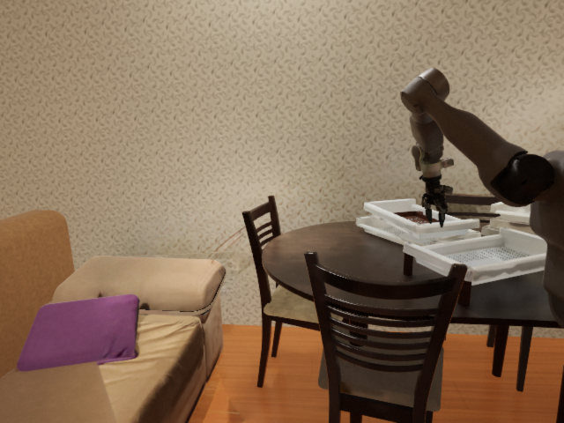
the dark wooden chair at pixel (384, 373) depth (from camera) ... 1.2 m
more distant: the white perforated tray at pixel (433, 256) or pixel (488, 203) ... pixel (488, 203)
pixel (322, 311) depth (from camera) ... 1.1 m
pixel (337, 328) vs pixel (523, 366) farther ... pixel (523, 366)
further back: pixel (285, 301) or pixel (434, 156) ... pixel (285, 301)
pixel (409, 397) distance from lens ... 1.1 m
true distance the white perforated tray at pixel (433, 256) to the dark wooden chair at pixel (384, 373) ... 0.4 m
